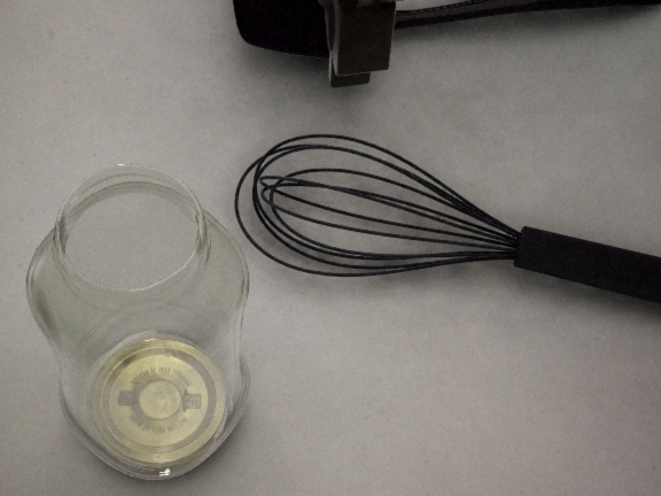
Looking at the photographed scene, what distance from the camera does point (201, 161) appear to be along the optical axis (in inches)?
31.79

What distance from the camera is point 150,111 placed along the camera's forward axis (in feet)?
2.69

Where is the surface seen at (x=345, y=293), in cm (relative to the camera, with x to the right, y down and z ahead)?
(0.8, 2.3, 77.4)

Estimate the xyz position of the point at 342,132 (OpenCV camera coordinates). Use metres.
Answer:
(0.006, -0.062, 0.820)

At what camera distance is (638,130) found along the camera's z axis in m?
0.83

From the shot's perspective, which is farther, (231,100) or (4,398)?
(231,100)

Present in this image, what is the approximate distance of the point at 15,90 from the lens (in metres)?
0.82

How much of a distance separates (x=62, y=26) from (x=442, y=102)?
215 mm

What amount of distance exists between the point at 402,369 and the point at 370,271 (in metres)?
0.06

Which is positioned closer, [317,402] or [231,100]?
[317,402]

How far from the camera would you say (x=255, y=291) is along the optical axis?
77.2 cm

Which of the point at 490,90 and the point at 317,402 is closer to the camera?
the point at 317,402

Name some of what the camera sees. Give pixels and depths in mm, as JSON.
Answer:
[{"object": "black whisk", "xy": [572, 257], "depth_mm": 755}, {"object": "clear container", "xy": [157, 404], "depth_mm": 627}]

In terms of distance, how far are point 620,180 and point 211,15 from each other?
0.24 metres

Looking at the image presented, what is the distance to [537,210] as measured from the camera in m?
0.80

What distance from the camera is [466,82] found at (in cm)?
83.9

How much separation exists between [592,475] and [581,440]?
19 millimetres

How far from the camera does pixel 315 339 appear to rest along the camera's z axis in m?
0.76
